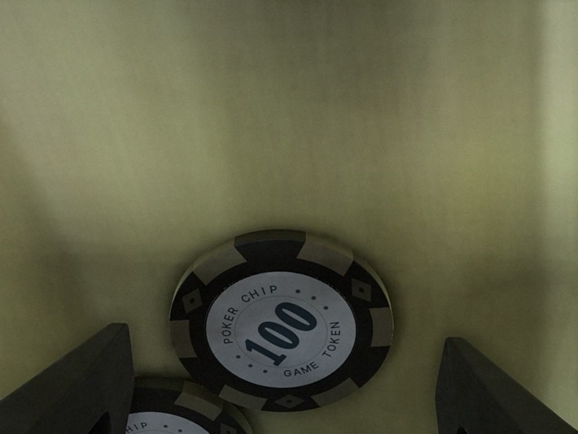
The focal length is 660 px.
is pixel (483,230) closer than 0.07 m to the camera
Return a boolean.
False
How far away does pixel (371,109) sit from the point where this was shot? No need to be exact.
Roughly 0.10 m from the viewpoint.
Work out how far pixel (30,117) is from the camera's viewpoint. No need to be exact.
Maybe 0.10 m.
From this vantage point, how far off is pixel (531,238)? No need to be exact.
Depth: 0.11 m.
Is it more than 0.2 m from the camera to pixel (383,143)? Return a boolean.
False
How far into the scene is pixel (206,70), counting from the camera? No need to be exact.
Pixel (206,70) sits about 0.10 m away.
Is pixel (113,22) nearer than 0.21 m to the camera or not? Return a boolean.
True
